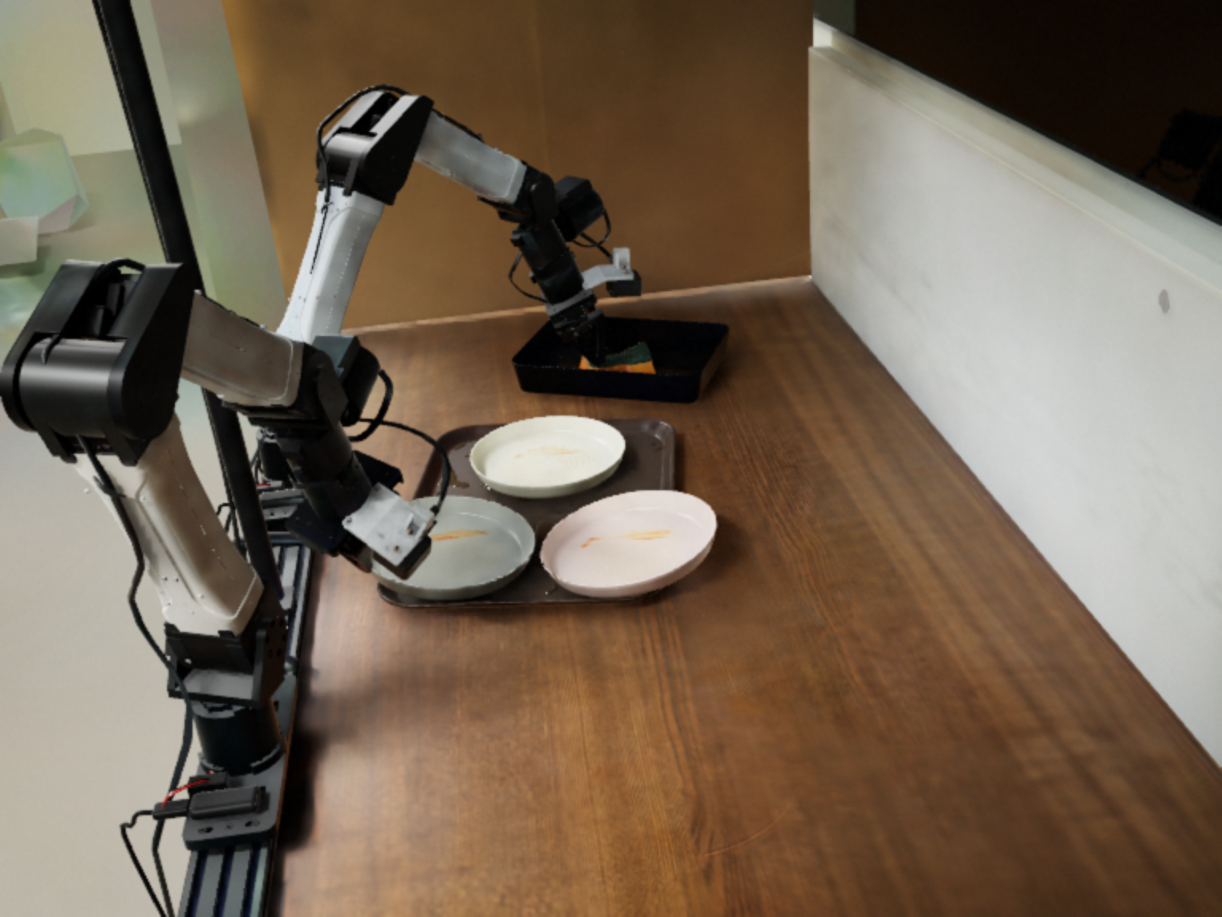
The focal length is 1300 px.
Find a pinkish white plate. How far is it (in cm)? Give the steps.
Location: (680, 535)
Edge pixels: (542, 566), (715, 522)
Span in the image = √((715 − 542)² + (566 − 522)²) = 179 px
Real span ≈ 18.4 cm
Depth = focal length × real span ÷ span in the image = 1300 × 18.4 ÷ 179 = 133.6 cm
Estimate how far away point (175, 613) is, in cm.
98.7
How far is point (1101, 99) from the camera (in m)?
1.155
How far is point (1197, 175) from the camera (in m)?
1.020
